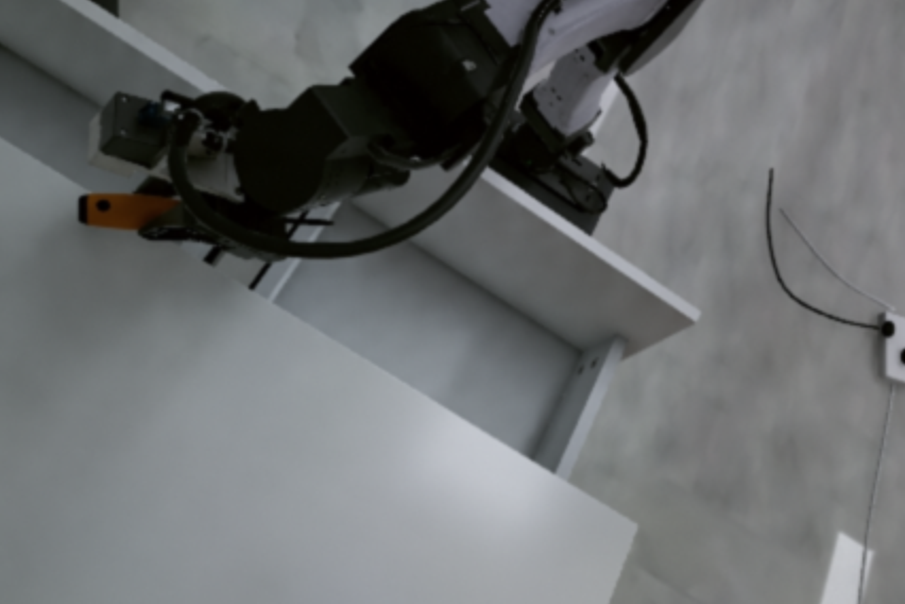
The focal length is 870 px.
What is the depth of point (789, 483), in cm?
175.2
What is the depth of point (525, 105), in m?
0.967
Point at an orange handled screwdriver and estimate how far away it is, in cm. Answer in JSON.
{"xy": [100, 215], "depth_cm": 60.5}
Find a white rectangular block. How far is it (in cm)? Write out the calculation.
Position in the image: (895, 362)
Opposite edges: (895, 315), (895, 382)
Apparent size = 382 − 315 = 67 px
Actual size ≈ 15.9 cm
Distance = focal length × actual size / apparent size = 870 × 15.9 / 67 = 206.5 cm
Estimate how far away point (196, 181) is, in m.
0.544
